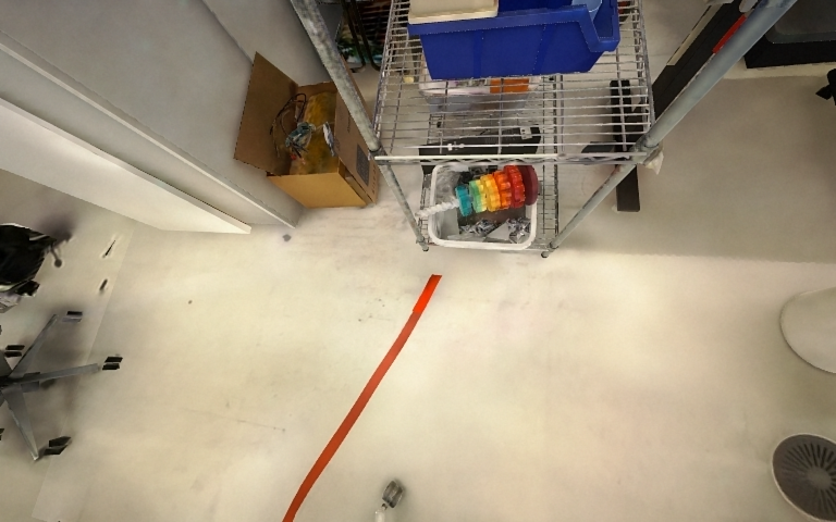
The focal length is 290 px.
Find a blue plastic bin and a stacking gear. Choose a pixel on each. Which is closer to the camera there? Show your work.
Blue plastic bin: at (560, 30), depth ≈ 48.9 cm
Stacking gear: at (504, 200), depth ≈ 93.3 cm
Depths: 48.9 < 93.3
Closer: blue plastic bin
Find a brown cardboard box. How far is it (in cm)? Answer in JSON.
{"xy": [303, 154], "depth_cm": 120.1}
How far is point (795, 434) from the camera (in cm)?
91.9
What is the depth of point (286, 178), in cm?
116.2
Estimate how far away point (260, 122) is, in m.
1.088
